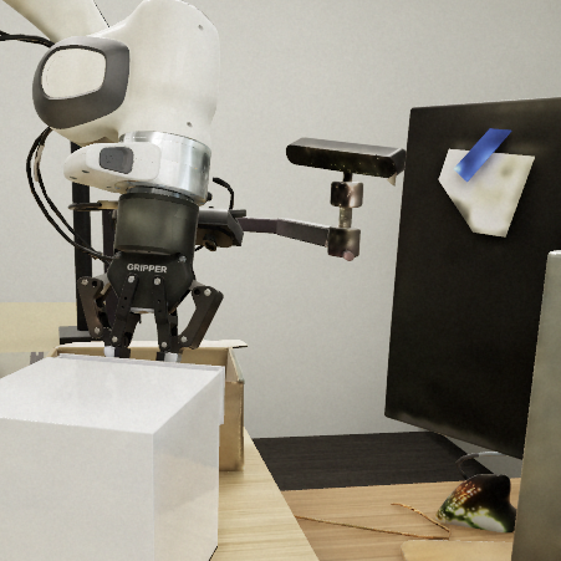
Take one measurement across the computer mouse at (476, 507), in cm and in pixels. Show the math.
Real span ≈ 6.7 cm
Endpoints: (474, 528), (480, 474)
Span in pixels = √((480 - 474)² + (528 - 474)²) = 54 px
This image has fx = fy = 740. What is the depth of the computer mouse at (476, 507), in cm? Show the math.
Depth = focal length · real span / span in pixels = 740 · 6.7 / 54 = 91.8 cm
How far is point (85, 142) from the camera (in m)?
0.72
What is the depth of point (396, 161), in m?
0.89
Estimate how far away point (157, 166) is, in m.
0.64
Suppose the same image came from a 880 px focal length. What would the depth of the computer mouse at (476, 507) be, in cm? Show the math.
Depth = focal length · real span / span in pixels = 880 · 6.7 / 54 = 109.2 cm
